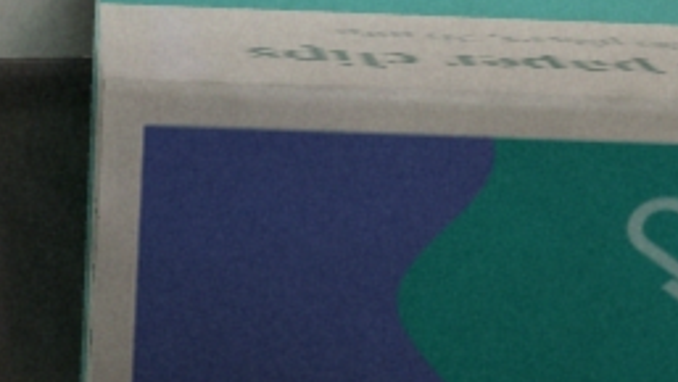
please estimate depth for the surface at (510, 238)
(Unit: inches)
5.3

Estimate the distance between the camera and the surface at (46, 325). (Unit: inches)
7.6

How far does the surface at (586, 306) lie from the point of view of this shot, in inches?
5.4

